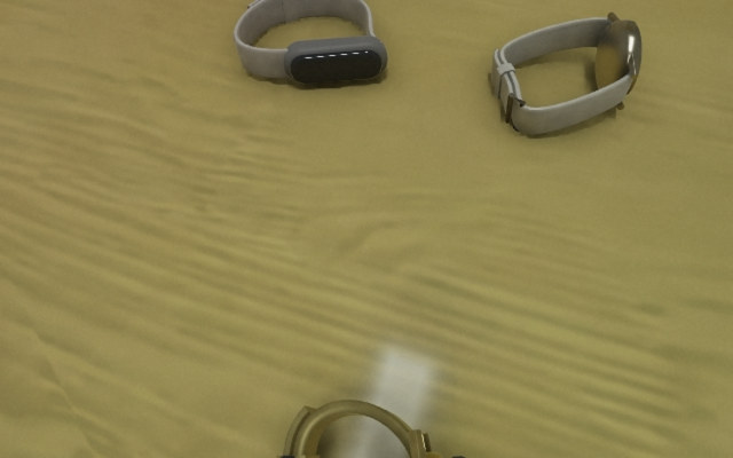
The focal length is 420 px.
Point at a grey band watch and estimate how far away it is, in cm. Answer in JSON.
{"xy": [367, 61], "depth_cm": 19.5}
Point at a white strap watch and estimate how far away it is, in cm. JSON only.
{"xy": [612, 52], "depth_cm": 18.2}
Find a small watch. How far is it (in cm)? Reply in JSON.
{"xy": [315, 424], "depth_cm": 9.7}
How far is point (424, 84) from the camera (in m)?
0.207
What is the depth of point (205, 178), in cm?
17.9
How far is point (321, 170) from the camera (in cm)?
18.1
